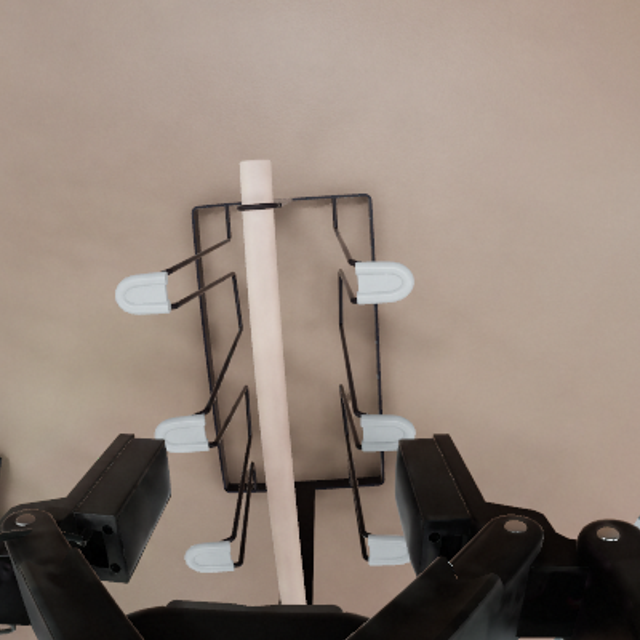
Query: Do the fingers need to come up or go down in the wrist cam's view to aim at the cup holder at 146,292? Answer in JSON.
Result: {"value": "up"}
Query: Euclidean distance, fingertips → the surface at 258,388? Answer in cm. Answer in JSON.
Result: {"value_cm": 8.2}
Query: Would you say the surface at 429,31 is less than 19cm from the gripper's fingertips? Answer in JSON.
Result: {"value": false}
